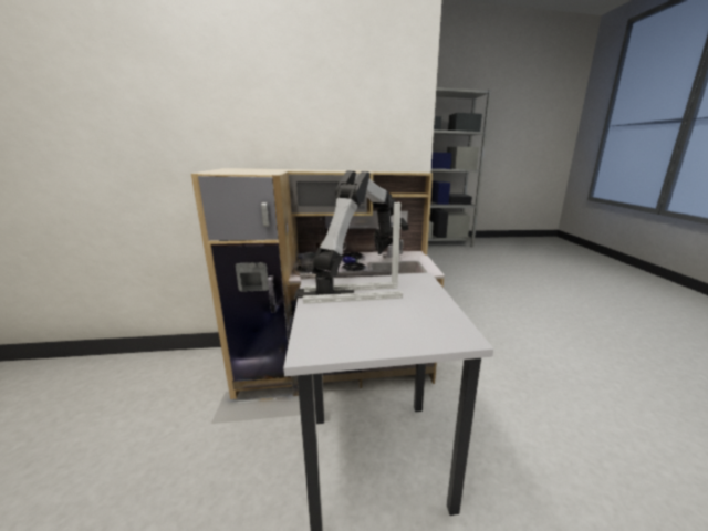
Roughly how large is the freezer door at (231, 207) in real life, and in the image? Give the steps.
Physical size ≈ 25.8 cm
Edges: (203, 208), (275, 207)
Apparent size = √((275 − 203)² + (208 − 207)²) = 72 px
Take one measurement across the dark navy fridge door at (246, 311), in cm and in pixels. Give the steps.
Physical size ≈ 25.6 cm
Edges: (222, 314), (285, 308)
Apparent size = √((285 − 222)² + (314 − 308)²) = 63 px
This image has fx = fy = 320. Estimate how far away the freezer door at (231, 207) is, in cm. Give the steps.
Distance = focal length × physical size ÷ apparent size = 320 × 25.8 ÷ 72 = 114.7 cm
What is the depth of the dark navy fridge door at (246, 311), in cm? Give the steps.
Distance = focal length × physical size ÷ apparent size = 320 × 25.6 ÷ 63 = 130.0 cm
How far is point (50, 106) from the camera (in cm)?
140.9
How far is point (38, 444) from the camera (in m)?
1.263
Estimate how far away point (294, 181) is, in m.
1.435
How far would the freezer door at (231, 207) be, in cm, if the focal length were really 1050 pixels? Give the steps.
Distance = focal length × physical size ÷ apparent size = 1050 × 25.8 ÷ 72 = 376.2 cm
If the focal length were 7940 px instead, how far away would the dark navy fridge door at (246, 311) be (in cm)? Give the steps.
Distance = focal length × physical size ÷ apparent size = 7940 × 25.6 ÷ 63 = 3226.4 cm
